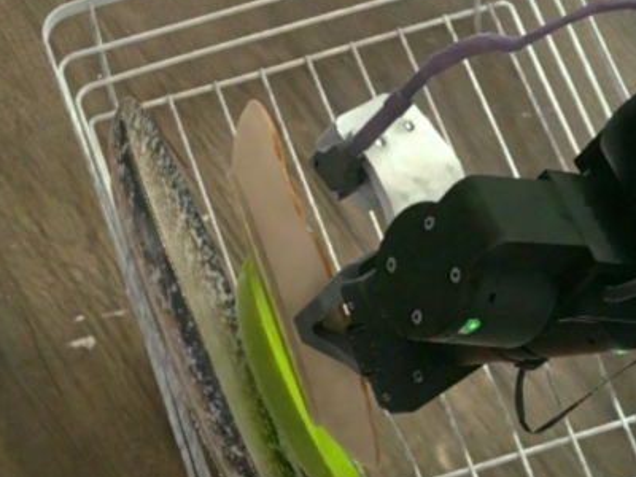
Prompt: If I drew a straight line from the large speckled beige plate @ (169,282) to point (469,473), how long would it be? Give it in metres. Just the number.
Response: 0.29

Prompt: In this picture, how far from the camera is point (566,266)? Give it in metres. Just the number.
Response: 1.06

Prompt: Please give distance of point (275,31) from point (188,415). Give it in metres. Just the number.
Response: 0.26

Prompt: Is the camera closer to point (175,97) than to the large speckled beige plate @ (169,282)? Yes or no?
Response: no

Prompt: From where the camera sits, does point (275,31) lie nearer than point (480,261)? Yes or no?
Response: no

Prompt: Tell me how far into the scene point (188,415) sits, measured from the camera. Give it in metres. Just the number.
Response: 1.48

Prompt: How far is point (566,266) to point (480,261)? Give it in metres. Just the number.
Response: 0.05

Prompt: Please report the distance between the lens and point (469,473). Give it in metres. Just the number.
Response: 1.45

